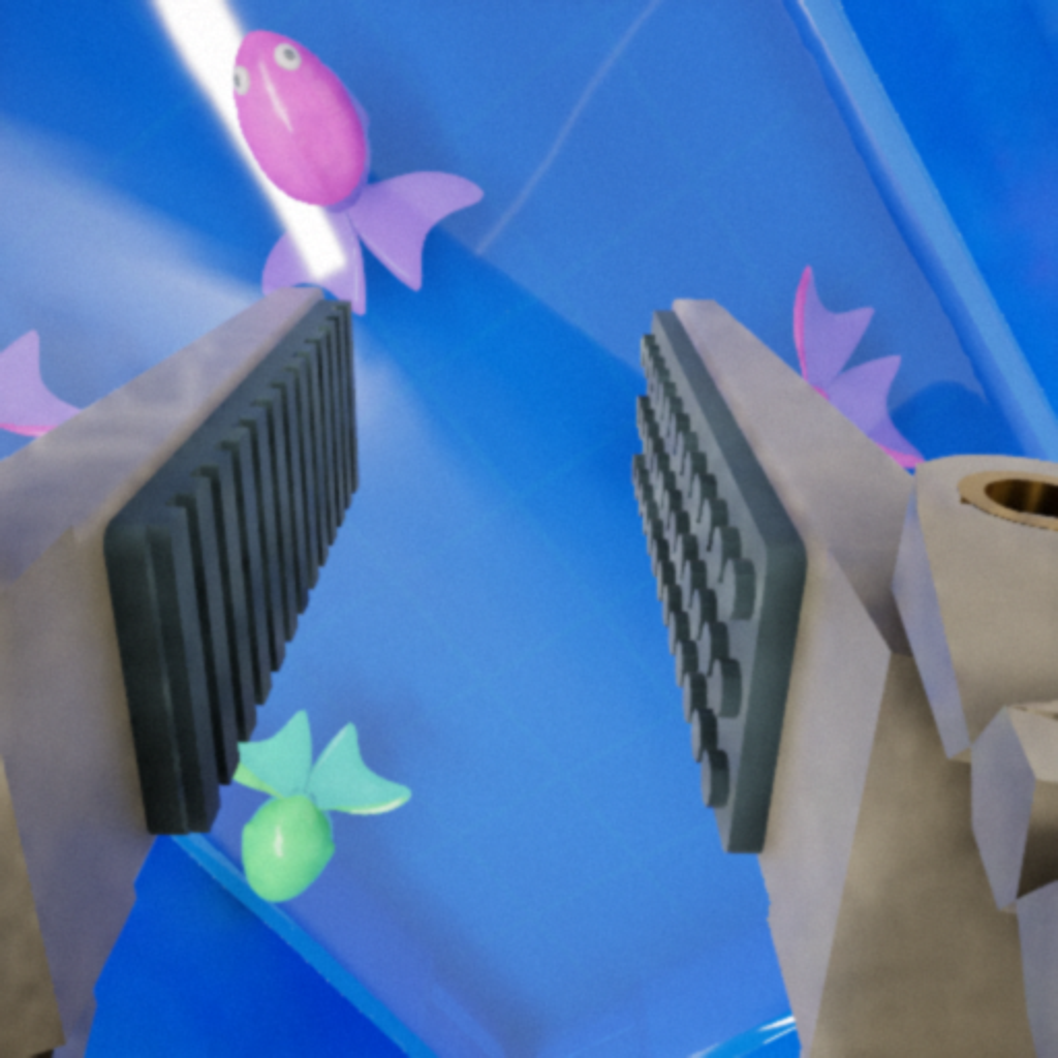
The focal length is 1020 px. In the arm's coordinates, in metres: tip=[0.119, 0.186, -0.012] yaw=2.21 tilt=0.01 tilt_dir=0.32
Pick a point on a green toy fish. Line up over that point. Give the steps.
Green toy fish: at (277, 850)
Spot straight below the gripper: (511, 285)
Gap right in the image ≈ -0.042 m
Gap up in the image ≈ -0.105 m
Image right, in the arm's axes = (cos(yaw), sin(yaw)) = (cos(2.21), sin(2.21)) = (-0.597, 0.803)
Image up, in the arm's axes = (-sin(yaw), cos(yaw)) = (-0.803, -0.597)
Move = gap right × image right + gap up × image up = -0.042 × (-0.597, 0.803) + (-0.105) × (-0.803, -0.597) = (0.109, 0.029) m
New position = tip + move = (0.119, 0.186) + (0.109, 0.029) = (0.228, 0.215) m
Distance to move = √(0.109² + 0.029²) = 0.113 m
Lined up before moving (within 0.02 m)? 0.113 ≥ 0.02, so no
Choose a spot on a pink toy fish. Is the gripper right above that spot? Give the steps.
Pink toy fish: at (275, 114)
Spot straight below the gripper: (511, 285)
Gap right in the image ≈ -0.033 m
Gap up in the image ≈ 0.023 m
Image right, in the arm's axes = (cos(yaw), sin(yaw)) = (cos(2.21), sin(2.21)) = (-0.597, 0.803)
Image up, in the arm's axes = (-sin(yaw), cos(yaw)) = (-0.803, -0.597)
Move = gap right × image right + gap up × image up = -0.033 × (-0.597, 0.803) + 0.023 × (-0.803, -0.597) = (0.001, -0.040) m
New position = tip + move = (0.119, 0.186) + (0.001, -0.040) = (0.120, 0.146) m
Distance to move = √(0.001² + (-0.040)²) = 0.040 m
Lined up (within 0.02 m)? 0.040 ≥ 0.02, so no
